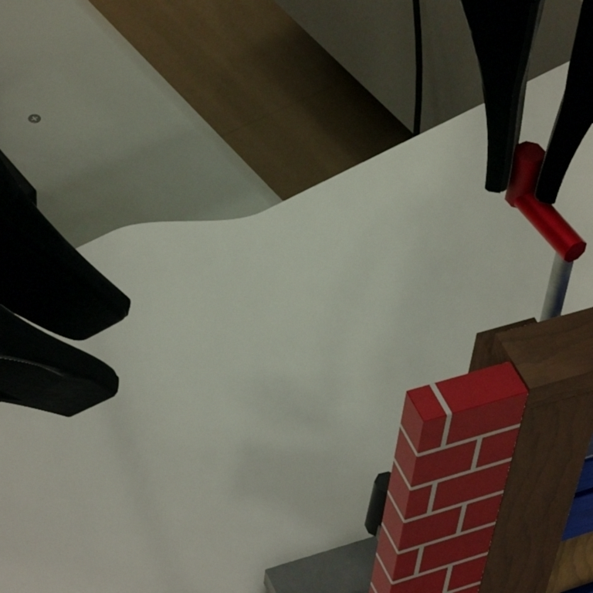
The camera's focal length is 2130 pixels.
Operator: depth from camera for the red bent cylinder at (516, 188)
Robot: 63.5 cm, roughly.
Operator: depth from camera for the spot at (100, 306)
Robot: 53.2 cm, roughly.
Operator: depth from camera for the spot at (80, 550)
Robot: 77.5 cm, roughly.
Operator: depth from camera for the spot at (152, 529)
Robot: 78.4 cm, roughly.
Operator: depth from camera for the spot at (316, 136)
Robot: 199.1 cm, roughly.
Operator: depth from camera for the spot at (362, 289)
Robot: 87.2 cm, roughly.
